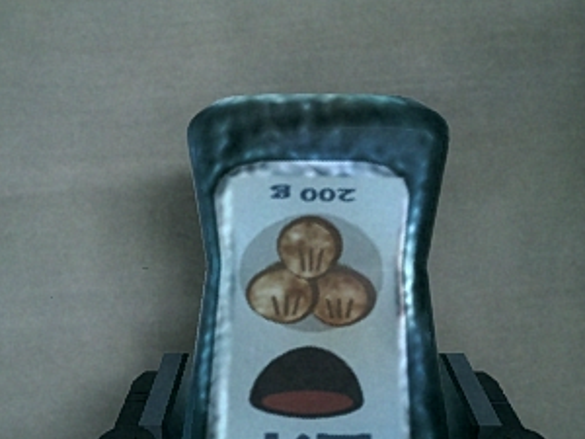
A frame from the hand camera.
### Judging by depth only, is pixel (289, 170) nearer to the viewer than pixel (562, 313)?
[a] No
[b] Yes
[b]

### Need depth of pixel (340, 143) from the camera.
[a] 15.4 centimeters
[b] 85.2 centimeters
[c] 27.3 centimeters
[d] 48.2 centimeters
[a]

### Who's closer to the camera, pixel (357, 317) or pixel (517, 147)?
[a] pixel (517, 147)
[b] pixel (357, 317)
[b]

### Give an estimate of the distance between pixel (156, 287) and pixel (562, 313).
[a] 6.4 centimeters
[b] 13.4 centimeters
[b]

### Compared with pixel (156, 287), is pixel (412, 201) farther from the camera?
[a] No
[b] Yes
[a]

### Estimate the true distance between pixel (412, 201) and pixel (517, 147).
[a] 8.2 centimeters
[b] 4.1 centimeters
[c] 2.1 centimeters
[a]

### Q: distance between pixel (289, 170) and pixel (340, 143)?
[a] 2.5 centimeters
[b] 1.3 centimeters
[b]

